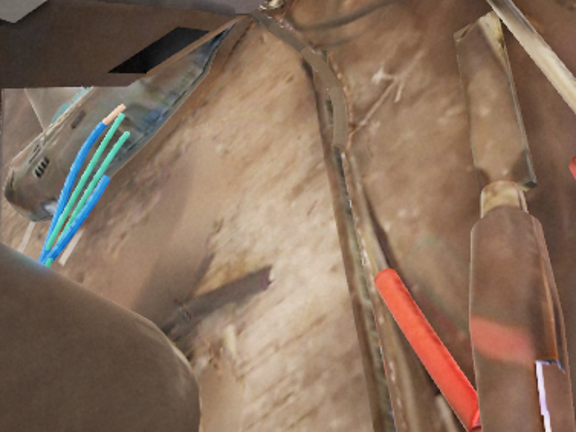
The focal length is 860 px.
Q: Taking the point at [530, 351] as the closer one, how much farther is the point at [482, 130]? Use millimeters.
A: About 80 millimetres further away.
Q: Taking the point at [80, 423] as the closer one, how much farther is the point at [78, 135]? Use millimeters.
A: About 176 millimetres further away.
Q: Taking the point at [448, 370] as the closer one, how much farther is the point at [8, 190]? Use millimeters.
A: About 228 millimetres further away.
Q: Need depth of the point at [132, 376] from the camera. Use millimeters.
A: 371 millimetres or so.
